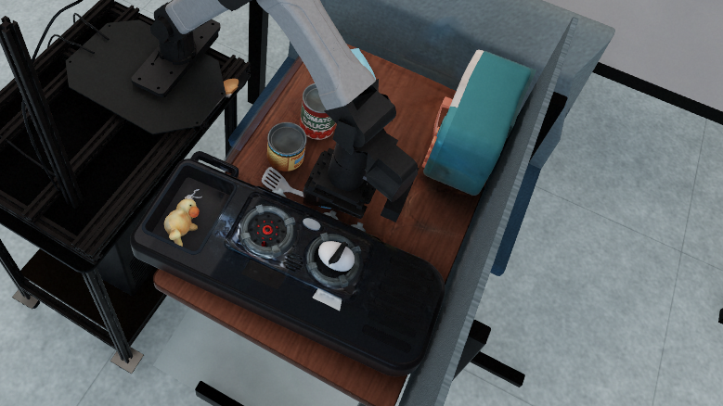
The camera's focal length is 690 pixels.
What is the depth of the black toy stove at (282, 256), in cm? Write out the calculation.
Physical size ≈ 46.7 cm
Endpoints: (155, 196), (434, 327)
Apparent size = √((434 − 155)² + (327 − 196)²) = 308 px
Depth = focal length × physical size ÷ apparent size = 690 × 46.7 ÷ 308 = 104.6 cm
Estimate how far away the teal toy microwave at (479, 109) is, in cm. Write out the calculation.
Physical size ≈ 23.7 cm
Endpoints: (448, 185), (502, 56)
Apparent size = √((502 − 448)² + (185 − 56)²) = 140 px
Depth = focal length × physical size ÷ apparent size = 690 × 23.7 ÷ 140 = 116.8 cm
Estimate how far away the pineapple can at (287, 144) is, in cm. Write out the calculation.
Physical size ≈ 8.3 cm
Endpoints: (287, 122), (287, 171)
Apparent size = 171 − 122 = 49 px
Depth = focal length × physical size ÷ apparent size = 690 × 8.3 ÷ 49 = 116.9 cm
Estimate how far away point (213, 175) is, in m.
1.11
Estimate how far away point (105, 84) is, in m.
1.23
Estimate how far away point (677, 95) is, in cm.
130.8
